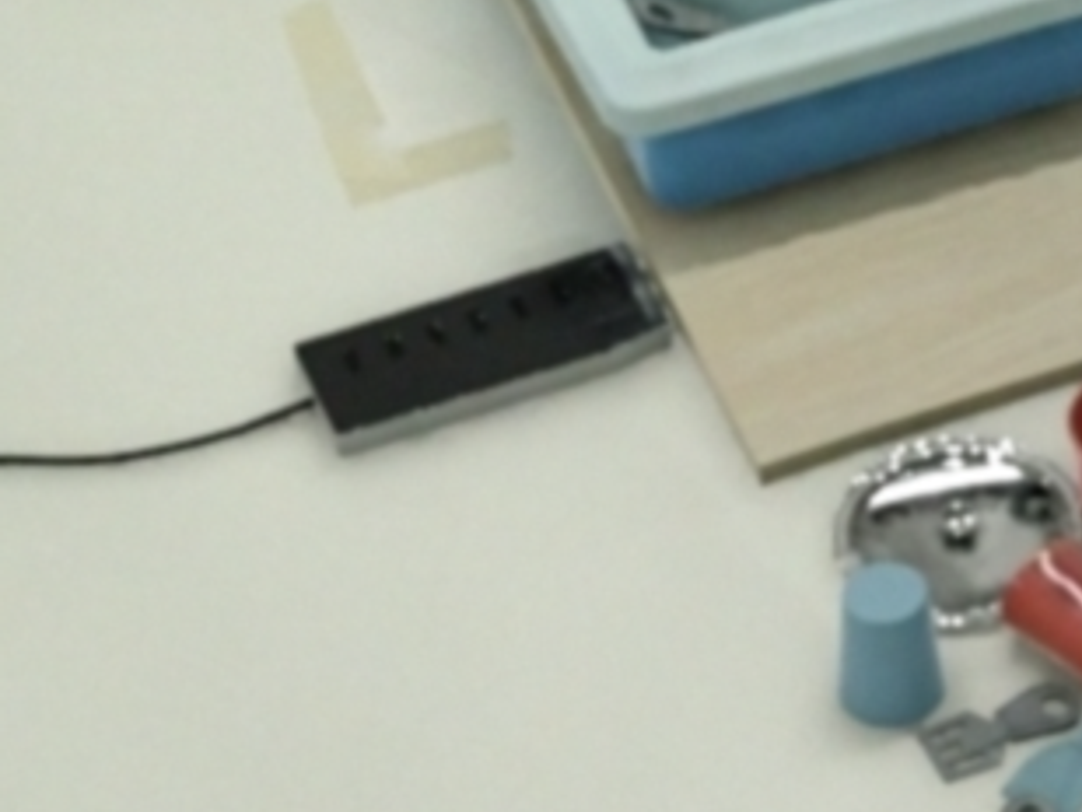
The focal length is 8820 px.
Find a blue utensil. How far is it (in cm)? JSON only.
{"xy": [1080, 771], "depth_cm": 332.6}
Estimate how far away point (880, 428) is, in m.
3.438
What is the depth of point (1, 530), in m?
3.435
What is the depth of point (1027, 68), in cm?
352.8
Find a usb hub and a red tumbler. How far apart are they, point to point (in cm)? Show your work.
Usb hub: at (432, 390), depth ≈ 345.7 cm
Red tumbler: at (1055, 575), depth ≈ 334.2 cm
Gap in the image plane ≈ 25.7 cm
Depth gap = 345.7 - 334.2 = 11.5 cm
Distance = sqrt(gap in the image plane^2 + depth gap^2) = sqrt(25.7^2 + 11.5^2) = 28.2 cm
